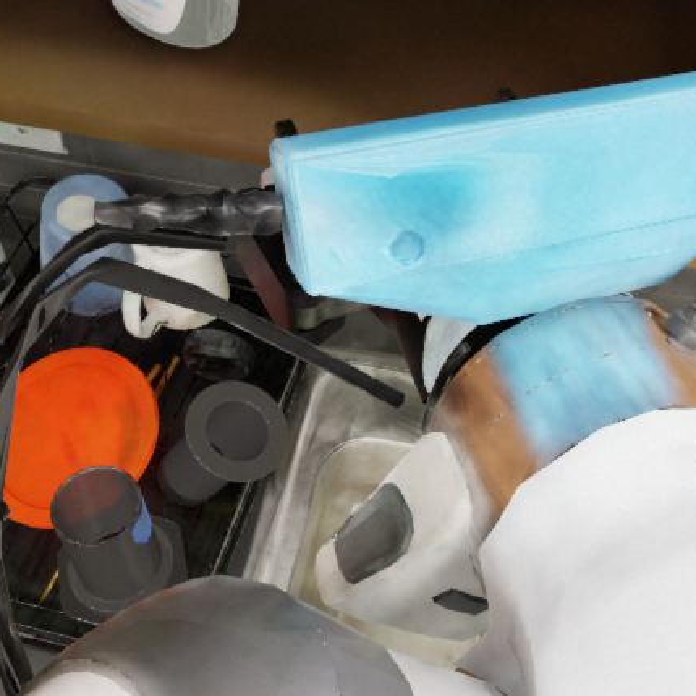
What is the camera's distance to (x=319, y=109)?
60.0 centimetres

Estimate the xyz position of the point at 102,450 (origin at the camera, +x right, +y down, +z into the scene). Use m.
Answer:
(-0.198, 0.083, 0.985)

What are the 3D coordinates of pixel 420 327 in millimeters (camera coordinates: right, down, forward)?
(23, -7, 356)

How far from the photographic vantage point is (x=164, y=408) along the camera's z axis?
1.09 metres

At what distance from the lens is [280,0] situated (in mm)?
646

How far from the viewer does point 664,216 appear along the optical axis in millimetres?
293

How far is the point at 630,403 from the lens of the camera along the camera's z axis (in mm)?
283

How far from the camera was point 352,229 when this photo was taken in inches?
10.75

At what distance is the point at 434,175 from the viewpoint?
0.895 ft

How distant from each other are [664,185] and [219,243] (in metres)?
0.12

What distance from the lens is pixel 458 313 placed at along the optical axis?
0.30 m

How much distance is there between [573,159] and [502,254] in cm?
3.1

